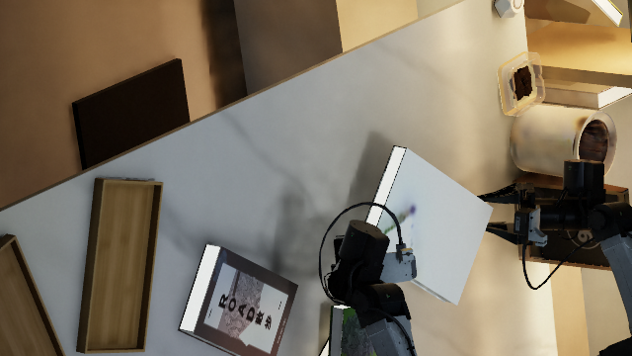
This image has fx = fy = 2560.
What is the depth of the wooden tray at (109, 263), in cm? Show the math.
True size ≈ 27.5 cm
Edges: (110, 352), (129, 180)
Size in the image = sqrt((129 - 110)^2 + (352 - 180)^2) = 173 px
Distance = focal length * true size / size in the image = 2560 * 27.5 / 173 = 406.9 cm
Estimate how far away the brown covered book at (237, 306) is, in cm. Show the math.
True size ≈ 15.7 cm
Edges: (223, 351), (252, 262)
Size in the image = sqrt((252 - 223)^2 + (351 - 262)^2) = 94 px
Distance = focal length * true size / size in the image = 2560 * 15.7 / 94 = 427.6 cm
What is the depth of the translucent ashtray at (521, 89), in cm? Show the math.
True size ≈ 10.6 cm
Edges: (517, 55), (525, 111)
Size in the image = sqrt((525 - 517)^2 + (111 - 55)^2) = 57 px
Distance = focal length * true size / size in the image = 2560 * 10.6 / 57 = 476.1 cm
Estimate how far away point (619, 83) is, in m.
4.724
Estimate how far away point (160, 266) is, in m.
4.126
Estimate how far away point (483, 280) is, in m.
4.809
